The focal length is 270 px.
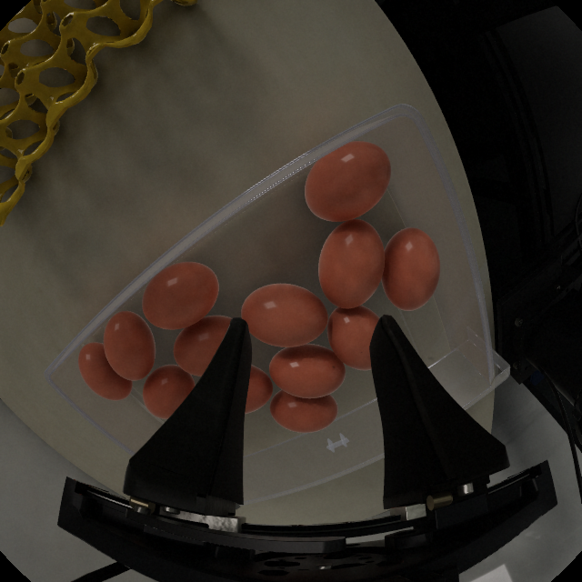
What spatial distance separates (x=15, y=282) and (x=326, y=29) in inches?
13.93

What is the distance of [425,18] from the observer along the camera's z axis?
253 millimetres

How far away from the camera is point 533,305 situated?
200 mm

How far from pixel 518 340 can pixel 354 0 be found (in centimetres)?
34.6

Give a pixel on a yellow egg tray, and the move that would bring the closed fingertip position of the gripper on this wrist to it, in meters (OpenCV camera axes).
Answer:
(89, 77), offset (-0.131, -0.146, -0.015)

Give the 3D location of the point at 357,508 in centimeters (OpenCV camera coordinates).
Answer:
(13.9, 45.4, 41.9)

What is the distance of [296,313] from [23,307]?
0.286 metres

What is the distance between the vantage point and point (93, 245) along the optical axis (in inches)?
6.69

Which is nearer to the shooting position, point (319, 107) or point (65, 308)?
point (319, 107)

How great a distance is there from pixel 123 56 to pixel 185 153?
10.1 centimetres

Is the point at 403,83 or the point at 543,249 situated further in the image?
the point at 543,249

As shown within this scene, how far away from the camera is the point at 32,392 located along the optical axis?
0.754ft

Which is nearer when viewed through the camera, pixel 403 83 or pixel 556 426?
pixel 403 83

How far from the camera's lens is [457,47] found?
274 millimetres

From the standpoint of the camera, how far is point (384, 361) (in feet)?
0.310

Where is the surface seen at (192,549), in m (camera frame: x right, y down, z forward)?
(-0.027, 0.071, 0.046)

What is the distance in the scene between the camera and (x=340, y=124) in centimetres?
15.4

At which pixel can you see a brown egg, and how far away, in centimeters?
(346, 256), 14.8 centimeters

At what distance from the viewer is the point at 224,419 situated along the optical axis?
6.5 cm
